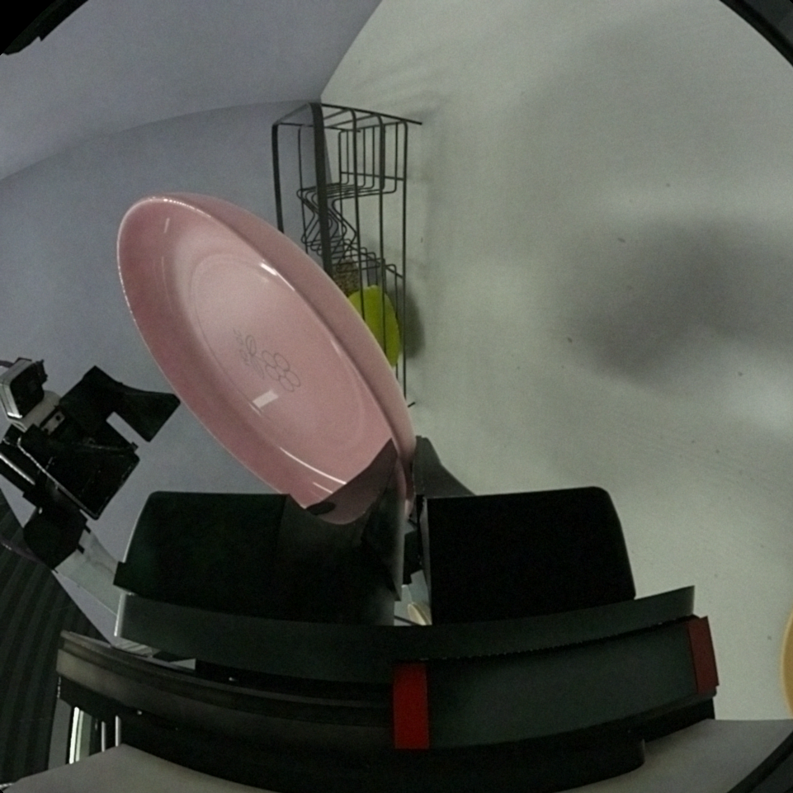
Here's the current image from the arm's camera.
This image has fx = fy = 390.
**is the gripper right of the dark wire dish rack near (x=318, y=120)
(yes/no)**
yes

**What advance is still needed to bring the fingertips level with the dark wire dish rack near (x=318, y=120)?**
Around 0.262 metres to go.

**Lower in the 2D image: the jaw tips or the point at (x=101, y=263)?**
In the 2D image, the jaw tips appear lower than the point at (x=101, y=263).

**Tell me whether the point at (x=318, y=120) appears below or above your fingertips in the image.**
In the image, the point at (x=318, y=120) is above the fingertips.

